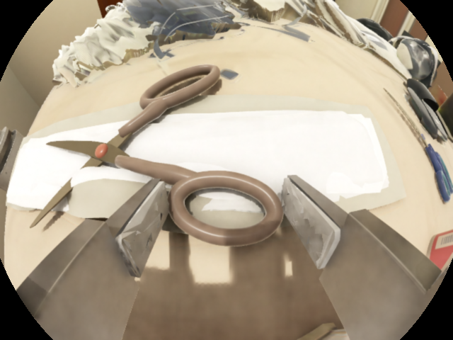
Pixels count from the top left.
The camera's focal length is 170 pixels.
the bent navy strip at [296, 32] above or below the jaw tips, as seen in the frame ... above
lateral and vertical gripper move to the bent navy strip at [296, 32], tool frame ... right by 5.4 inches, then up by 8.0 inches
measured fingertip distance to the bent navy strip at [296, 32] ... 12.7 inches
